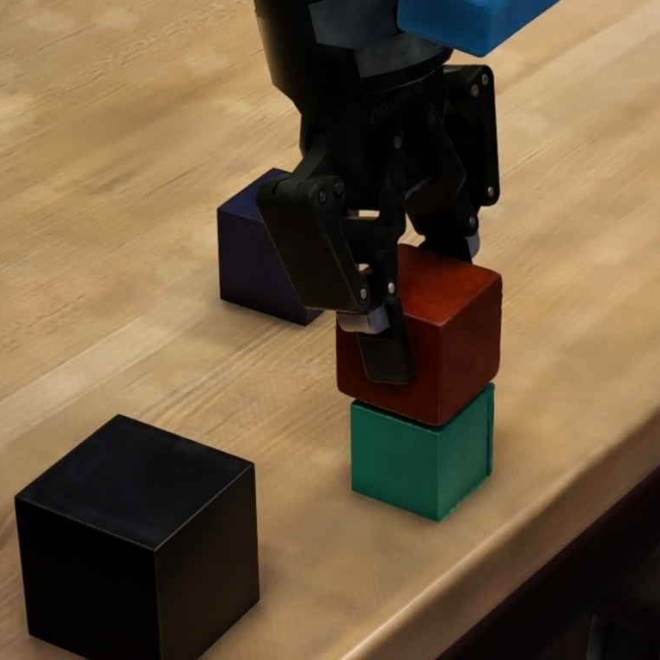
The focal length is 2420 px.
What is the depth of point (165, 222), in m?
1.232
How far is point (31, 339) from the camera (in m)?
1.135
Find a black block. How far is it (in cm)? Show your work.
Position in the image: (174, 553)
Edge pixels: (18, 537), (257, 537)
Apparent span = 257 - 18 = 239 px
Real span ≈ 9.3 cm
Depth = focal length × real span / apparent span = 2420 × 9.3 / 239 = 94.2 cm
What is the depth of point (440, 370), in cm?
97.2
